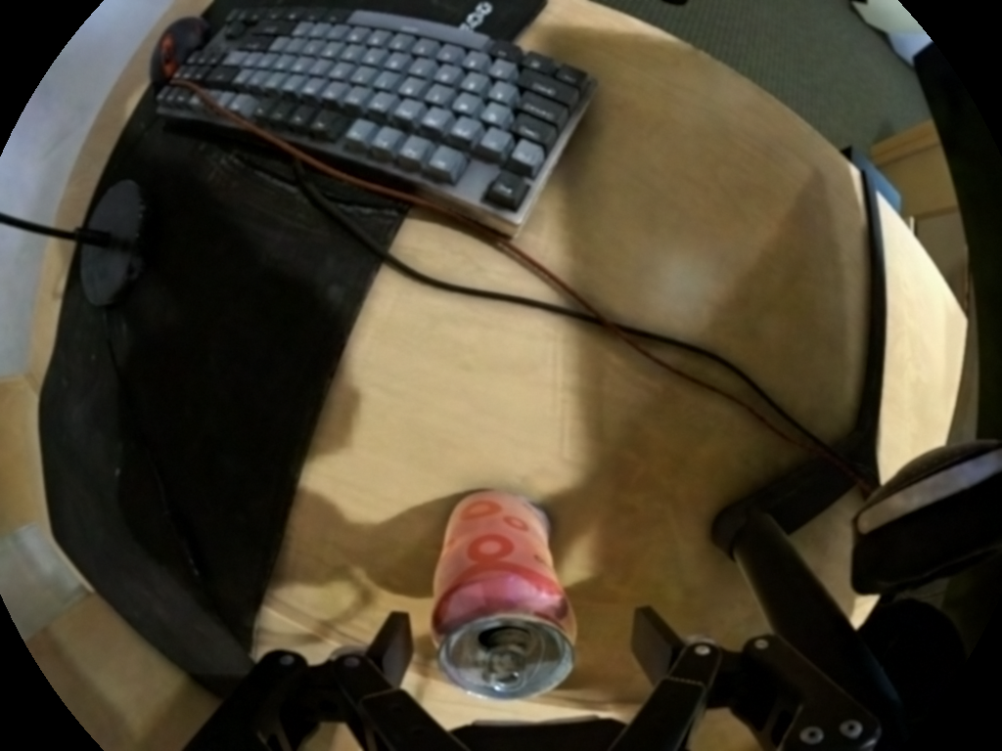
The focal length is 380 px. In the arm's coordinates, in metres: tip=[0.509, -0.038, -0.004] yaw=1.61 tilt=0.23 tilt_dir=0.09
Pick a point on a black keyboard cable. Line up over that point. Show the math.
Black keyboard cable: at (476, 293)
Where the gripper would land: (512, 522)
Offset right in the picture ≈ -0.021 m
Offset up in the picture ≈ 0.142 m
Picture right, in the arm's axes = (cos(yaw), sin(yaw)) = (cos(1.61), sin(1.61)) = (-0.039, 0.999)
Picture up, in the arm's axes = (-sin(yaw), cos(yaw)) = (-0.999, -0.039)
Move = offset right · picture right + offset up · picture up = -0.021 · (-0.039, 0.999) + 0.142 · (-0.999, -0.039) = (-0.141, -0.027) m
Target = tip + move = (0.509, -0.038) + (-0.141, -0.027) = (0.368, -0.065) m
Length of the move = √((-0.141)² + (-0.027)²) = 0.144 m
Lined up before the move (within 0.02 m)? 0.144 ≥ 0.02, so no
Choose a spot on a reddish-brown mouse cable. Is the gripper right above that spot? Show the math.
Reddish-brown mouse cable: at (591, 307)
Where the gripper would land: (512, 522)
Offset right in the picture ≈ 0.046 m
Offset up in the picture ≈ 0.134 m
Picture right, in the arm's axes = (cos(yaw), sin(yaw)) = (cos(1.61), sin(1.61)) = (-0.039, 0.999)
Picture up, in the arm's axes = (-sin(yaw), cos(yaw)) = (-0.999, -0.039)
Move = offset right · picture right + offset up · picture up = 0.046 · (-0.039, 0.999) + 0.134 · (-0.999, -0.039) = (-0.136, 0.041) m
Target = tip + move = (0.509, -0.038) + (-0.136, 0.041) = (0.373, 0.003) m
Length of the move = √((-0.136)² + 0.041²) = 0.142 m
Lined up (within 0.02 m)? 0.142 ≥ 0.02, so no
